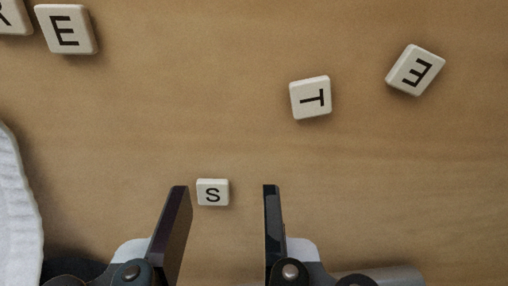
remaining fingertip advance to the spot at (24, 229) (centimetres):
1.2
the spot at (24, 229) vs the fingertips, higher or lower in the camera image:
lower
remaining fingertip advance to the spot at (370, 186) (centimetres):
2.9
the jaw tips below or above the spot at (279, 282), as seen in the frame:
above
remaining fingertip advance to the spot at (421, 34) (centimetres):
3.1
